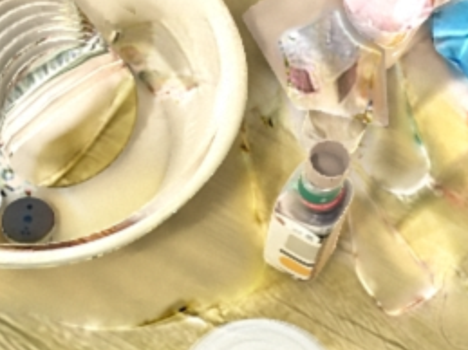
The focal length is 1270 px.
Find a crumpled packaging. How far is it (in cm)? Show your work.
Pixel: (333, 71)
Endpoints: (283, 86), (363, 35)
Apparent size = √((363 − 283)² + (86 − 35)²) = 95 px
Actual size ≈ 8.9 cm
Depth = focal length × actual size / apparent size = 1270 × 8.9 / 95 = 119.0 cm
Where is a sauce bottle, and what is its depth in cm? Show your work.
Pixel: (315, 219)
Endpoints: (278, 196), (343, 220)
Apparent size = √((343 − 278)² + (220 − 196)²) = 69 px
Actual size ≈ 6.1 cm
Depth = focal length × actual size / apparent size = 1270 × 6.1 / 69 = 112.3 cm
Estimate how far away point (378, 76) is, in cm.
120.0
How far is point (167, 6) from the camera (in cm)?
117.5
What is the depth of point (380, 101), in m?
1.19
